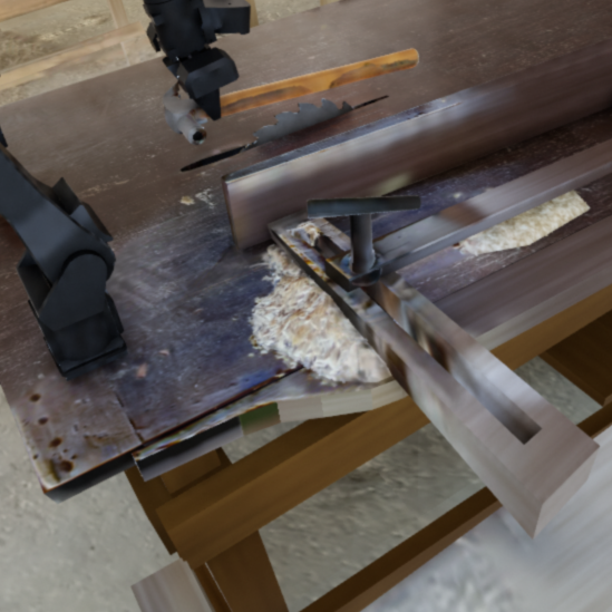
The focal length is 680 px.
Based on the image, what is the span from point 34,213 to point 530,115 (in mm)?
622

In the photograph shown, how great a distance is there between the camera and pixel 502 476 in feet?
1.626

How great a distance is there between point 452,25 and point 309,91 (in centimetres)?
44.4

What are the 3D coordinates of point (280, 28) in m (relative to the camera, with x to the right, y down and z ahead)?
(-0.048, -0.512, 1.285)

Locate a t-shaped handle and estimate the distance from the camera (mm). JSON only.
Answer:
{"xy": [363, 222], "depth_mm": 619}

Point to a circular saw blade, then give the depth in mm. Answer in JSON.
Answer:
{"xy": [331, 110], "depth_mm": 990}

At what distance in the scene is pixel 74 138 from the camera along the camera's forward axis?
101.4 cm

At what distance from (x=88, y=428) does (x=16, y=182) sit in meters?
0.214

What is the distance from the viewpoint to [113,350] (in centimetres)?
63.8

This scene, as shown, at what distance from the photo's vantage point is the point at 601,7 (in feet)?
4.014

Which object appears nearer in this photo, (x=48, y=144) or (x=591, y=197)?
(x=591, y=197)

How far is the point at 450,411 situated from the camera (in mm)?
536

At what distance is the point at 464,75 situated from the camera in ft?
3.487

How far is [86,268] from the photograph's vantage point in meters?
0.563

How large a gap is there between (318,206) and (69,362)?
269mm

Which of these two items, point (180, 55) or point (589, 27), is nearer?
point (180, 55)

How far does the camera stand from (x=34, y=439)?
1.908ft

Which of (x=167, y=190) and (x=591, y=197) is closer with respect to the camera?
(x=591, y=197)

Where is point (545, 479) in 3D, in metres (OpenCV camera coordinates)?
(0.168, 0.122, 0.480)
